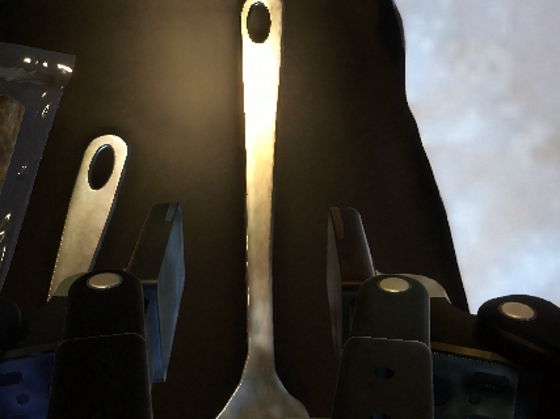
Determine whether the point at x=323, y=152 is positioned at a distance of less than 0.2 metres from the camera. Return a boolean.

False

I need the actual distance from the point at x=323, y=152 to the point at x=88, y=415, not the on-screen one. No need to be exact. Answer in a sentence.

The 3D distance between the point at x=323, y=152 and the point at x=88, y=415 comes to 22 centimetres.

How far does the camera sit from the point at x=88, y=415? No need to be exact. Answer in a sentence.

Relative to the camera, the point at x=88, y=415 sits at a depth of 8 centimetres.

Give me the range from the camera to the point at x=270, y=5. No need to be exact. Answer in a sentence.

The depth of the point at x=270, y=5 is 31 centimetres.

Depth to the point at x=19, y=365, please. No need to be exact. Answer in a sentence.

The point at x=19, y=365 sits 11 centimetres from the camera.

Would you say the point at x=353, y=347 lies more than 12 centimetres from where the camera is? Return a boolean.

False

